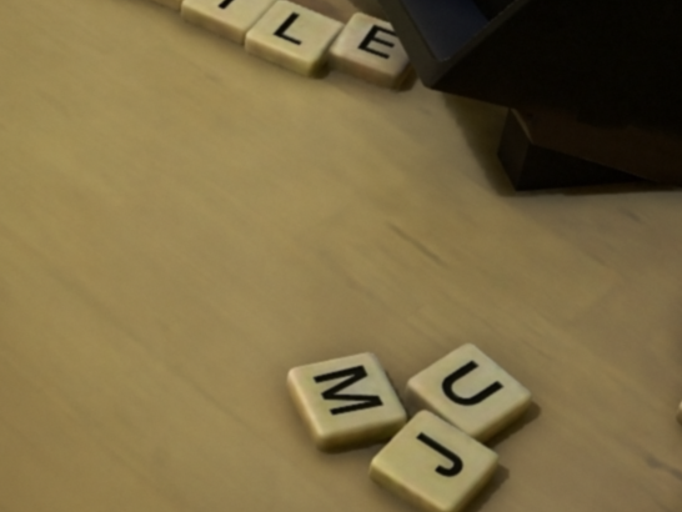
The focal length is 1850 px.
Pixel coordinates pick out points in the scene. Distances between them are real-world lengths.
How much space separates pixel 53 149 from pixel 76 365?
65 mm

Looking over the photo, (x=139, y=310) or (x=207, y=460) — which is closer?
(x=207, y=460)

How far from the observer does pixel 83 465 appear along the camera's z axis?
1.159ft

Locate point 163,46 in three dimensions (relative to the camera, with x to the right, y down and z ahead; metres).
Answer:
(-0.043, -0.051, 0.448)

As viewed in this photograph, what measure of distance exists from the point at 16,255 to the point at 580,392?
12.1 centimetres

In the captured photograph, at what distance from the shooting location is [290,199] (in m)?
0.415

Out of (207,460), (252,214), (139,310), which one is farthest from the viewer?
(252,214)

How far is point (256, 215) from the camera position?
41.0 centimetres

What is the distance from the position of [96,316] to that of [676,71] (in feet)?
0.457

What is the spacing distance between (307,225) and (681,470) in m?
0.098

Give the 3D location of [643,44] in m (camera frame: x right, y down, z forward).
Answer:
(0.066, -0.046, 0.403)

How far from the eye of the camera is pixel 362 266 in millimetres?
402

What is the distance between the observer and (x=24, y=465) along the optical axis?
1.153 ft

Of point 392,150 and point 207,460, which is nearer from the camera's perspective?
point 207,460

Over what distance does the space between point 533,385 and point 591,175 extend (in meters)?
0.067

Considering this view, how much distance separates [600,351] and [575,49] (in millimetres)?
65

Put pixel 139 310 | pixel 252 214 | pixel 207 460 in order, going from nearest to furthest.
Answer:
1. pixel 207 460
2. pixel 139 310
3. pixel 252 214

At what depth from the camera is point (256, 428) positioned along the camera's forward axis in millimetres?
365

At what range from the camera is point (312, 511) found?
1.156ft

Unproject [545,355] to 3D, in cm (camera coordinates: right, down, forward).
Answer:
(4.3, 2.1, 39.0)

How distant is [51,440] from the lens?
357mm

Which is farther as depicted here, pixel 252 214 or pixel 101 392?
pixel 252 214

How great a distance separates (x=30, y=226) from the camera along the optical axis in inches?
15.66
